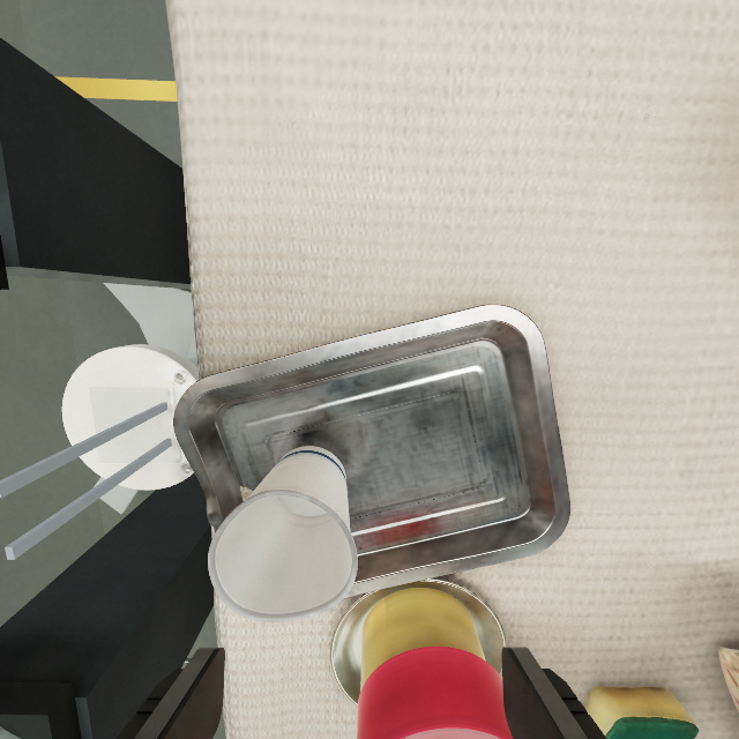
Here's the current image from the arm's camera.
line length the yellow tape at (403, 611) to the white cup at (298, 504) (millimetres): 111
the tray at (434, 461) to the point at (240, 428) straight line (millimetres): 144
range to the tray at (434, 461) (millimetres): 259
the point at (136, 666) depth beyond the yellow tape at (403, 611) (millimetres): 113
distance camera to the white cup at (298, 504) (millimetres): 257
the point at (263, 457) camera range (millimetres): 258
farther from lens, the point at (460, 664) or the point at (45, 221): point at (45, 221)
